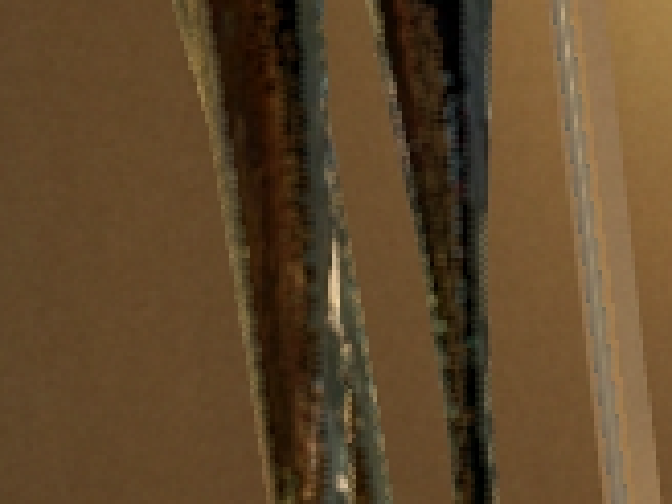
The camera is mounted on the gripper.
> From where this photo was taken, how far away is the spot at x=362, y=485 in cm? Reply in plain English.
The depth is 19.1 centimetres.
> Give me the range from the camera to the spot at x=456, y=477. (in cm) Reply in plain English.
19.5 centimetres from the camera.
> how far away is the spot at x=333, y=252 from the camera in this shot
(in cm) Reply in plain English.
18.8 centimetres, roughly.
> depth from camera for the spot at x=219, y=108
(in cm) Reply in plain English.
Roughly 18.7 centimetres.
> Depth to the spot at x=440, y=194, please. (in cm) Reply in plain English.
The depth is 19.2 centimetres.
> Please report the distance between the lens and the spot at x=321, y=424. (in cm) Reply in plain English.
18.8 centimetres or so.
